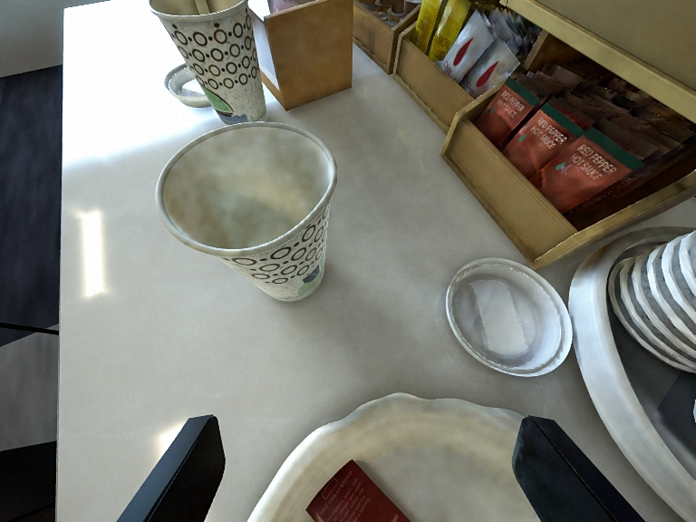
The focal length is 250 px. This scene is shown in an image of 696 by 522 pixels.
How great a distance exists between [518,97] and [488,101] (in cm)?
3.2

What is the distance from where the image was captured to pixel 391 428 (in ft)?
0.518

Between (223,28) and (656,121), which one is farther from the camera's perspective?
(223,28)

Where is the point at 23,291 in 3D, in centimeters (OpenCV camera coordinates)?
(-147.4, 13.8, 112.0)

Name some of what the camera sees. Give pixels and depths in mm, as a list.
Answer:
- lid (512, 336): 195 mm
- paper cup (268, 194): 184 mm

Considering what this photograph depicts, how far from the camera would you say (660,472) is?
0.140 meters

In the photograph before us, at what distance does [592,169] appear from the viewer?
18.2 centimetres

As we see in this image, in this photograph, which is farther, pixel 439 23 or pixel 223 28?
pixel 439 23

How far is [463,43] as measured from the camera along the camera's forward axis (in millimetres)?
257

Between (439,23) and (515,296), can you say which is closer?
(515,296)

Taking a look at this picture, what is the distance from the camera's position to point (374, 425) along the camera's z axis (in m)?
0.155

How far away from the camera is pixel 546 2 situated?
0.155 metres

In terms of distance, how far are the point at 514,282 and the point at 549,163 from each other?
0.340 ft

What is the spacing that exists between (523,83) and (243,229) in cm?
27.8

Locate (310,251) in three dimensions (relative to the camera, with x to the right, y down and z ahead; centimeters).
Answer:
(-2.2, -0.6, 14.6)

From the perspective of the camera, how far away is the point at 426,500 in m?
0.153

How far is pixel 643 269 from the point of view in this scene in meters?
0.174

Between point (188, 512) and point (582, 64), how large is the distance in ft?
1.300
